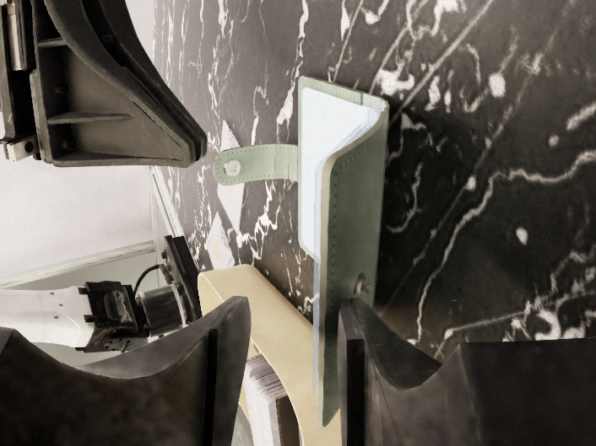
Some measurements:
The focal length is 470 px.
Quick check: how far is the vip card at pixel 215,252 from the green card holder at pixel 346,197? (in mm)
Close to 373 mm.
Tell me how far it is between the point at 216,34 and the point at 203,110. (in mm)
Around 86 mm.
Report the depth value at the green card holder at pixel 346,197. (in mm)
Roughly 131 mm from the viewpoint.
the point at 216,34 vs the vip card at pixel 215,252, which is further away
The vip card at pixel 215,252, I'd say.
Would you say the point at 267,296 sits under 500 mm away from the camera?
yes
